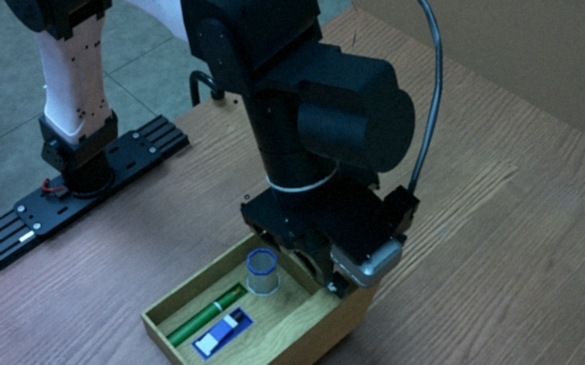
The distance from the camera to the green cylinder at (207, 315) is 834 millimetres.
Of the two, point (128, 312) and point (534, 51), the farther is point (534, 51).
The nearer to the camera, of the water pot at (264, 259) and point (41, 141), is the water pot at (264, 259).
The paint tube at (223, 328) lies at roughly 823 millimetres from the camera.
